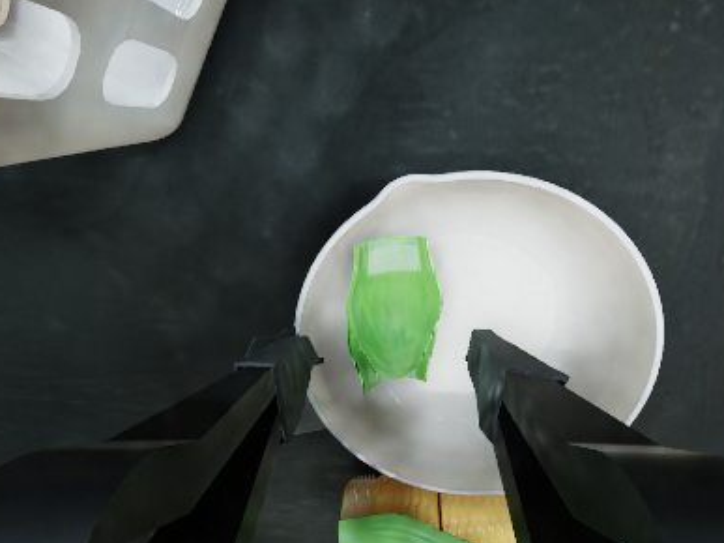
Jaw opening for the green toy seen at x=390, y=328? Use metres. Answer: About 0.035 meters across.
